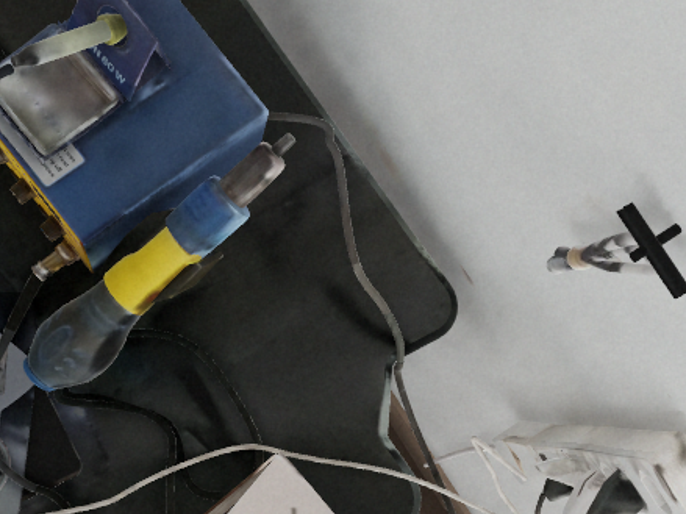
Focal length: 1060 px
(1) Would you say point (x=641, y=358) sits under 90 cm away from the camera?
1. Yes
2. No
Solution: 1.
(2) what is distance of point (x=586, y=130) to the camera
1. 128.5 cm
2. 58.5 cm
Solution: 2.
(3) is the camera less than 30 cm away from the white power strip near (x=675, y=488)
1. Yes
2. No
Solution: 2.
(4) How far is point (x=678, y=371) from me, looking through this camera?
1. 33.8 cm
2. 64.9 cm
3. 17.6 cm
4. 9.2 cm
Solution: 2.
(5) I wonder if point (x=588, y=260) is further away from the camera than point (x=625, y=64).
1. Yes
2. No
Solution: 1.
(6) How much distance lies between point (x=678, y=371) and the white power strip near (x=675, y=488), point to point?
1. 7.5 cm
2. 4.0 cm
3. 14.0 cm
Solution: 1.
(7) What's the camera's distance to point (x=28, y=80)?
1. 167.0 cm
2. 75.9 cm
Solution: 2.
